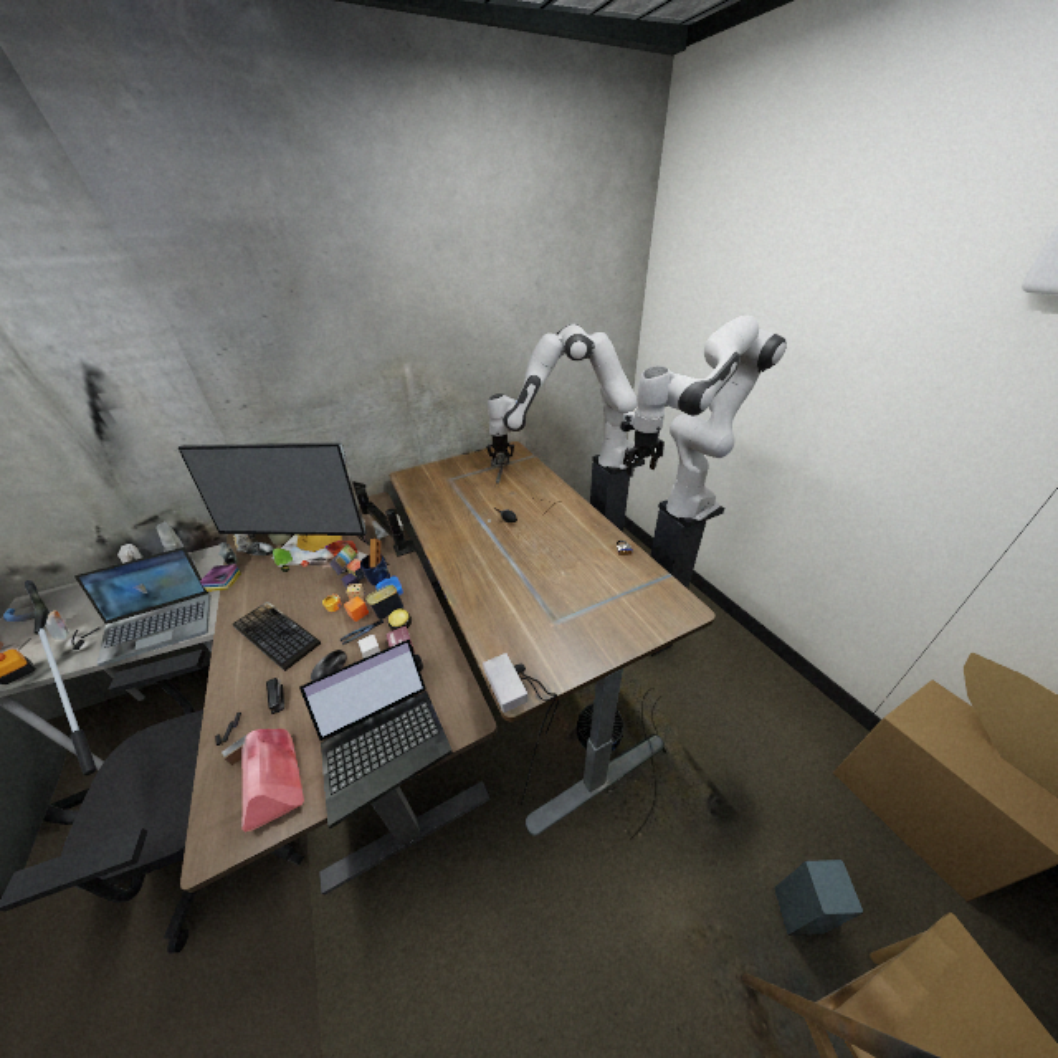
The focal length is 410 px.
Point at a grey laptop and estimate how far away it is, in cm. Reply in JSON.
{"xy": [113, 586], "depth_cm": 151.8}
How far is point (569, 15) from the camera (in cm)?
145.3
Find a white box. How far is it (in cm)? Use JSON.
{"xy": [498, 670], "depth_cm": 112.1}
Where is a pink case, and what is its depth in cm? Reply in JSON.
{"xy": [276, 771], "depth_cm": 100.4}
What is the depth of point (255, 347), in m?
1.616
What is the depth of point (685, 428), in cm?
152.5
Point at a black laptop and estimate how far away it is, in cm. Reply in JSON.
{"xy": [399, 729], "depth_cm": 112.6}
